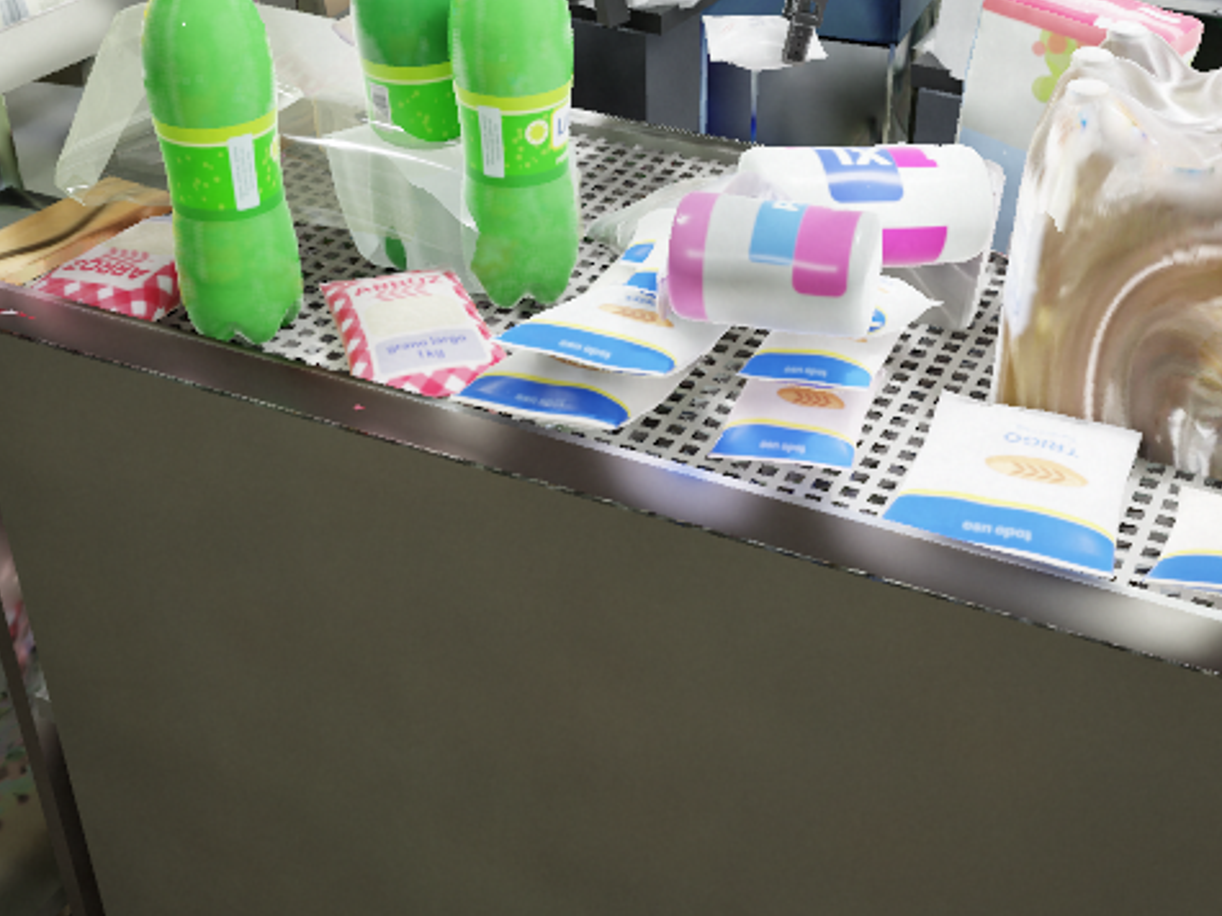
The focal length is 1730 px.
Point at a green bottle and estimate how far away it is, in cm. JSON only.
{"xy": [520, 91], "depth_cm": 140.9}
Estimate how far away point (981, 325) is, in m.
1.52
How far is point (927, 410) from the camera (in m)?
1.40
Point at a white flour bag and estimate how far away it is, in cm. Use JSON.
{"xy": [1014, 508], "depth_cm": 119.7}
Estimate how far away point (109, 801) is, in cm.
182.4
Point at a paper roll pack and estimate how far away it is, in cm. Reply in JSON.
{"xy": [922, 191], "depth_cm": 134.3}
